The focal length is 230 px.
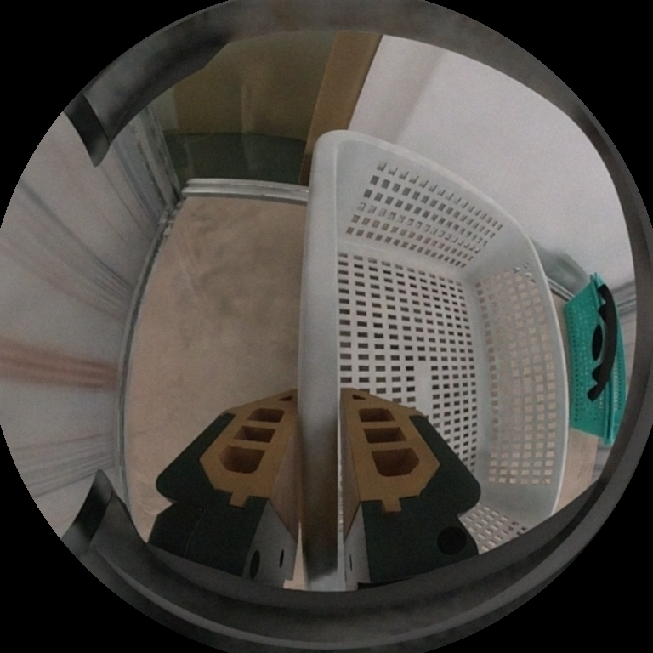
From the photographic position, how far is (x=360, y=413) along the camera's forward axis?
7.5cm

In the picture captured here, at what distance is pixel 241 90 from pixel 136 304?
5.375 feet

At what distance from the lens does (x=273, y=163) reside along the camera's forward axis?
1.210 meters

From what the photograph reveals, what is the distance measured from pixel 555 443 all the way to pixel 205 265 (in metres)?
0.404

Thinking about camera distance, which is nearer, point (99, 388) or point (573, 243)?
point (99, 388)

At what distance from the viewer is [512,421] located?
0.186 meters

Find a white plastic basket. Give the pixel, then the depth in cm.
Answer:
[354, 167], 14.8 cm

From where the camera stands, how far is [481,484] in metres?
0.191

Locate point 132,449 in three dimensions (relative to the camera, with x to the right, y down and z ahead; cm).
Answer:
(-18.8, 11.9, 15.0)

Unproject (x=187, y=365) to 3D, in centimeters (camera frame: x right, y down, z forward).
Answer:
(-12.5, 3.5, 18.4)

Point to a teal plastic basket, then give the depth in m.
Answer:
[587, 289], 0.264 m

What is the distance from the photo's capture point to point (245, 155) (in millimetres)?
1193

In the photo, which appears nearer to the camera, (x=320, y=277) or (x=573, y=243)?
(x=320, y=277)

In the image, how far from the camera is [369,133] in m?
0.232

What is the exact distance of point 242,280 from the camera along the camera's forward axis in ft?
0.702

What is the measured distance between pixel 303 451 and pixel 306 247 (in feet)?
0.240

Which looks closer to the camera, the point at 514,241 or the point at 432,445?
the point at 432,445

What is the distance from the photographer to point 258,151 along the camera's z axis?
4.005 ft

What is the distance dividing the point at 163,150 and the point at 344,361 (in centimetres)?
30.6
